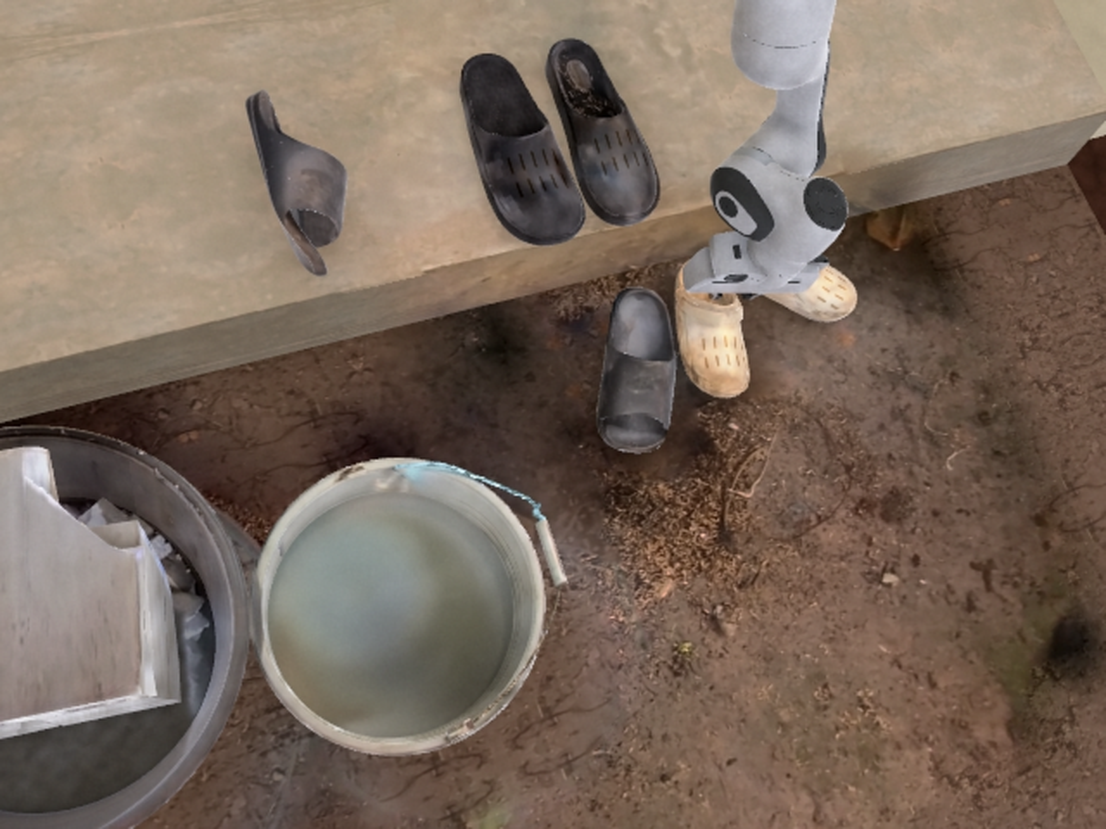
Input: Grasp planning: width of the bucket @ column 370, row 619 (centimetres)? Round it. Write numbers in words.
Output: thirty-two centimetres
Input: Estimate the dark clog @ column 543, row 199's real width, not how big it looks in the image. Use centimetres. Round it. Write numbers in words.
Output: eleven centimetres
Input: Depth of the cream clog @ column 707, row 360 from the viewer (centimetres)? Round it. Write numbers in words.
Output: one hundred forty-eight centimetres
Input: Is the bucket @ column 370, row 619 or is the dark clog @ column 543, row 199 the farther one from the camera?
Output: the dark clog
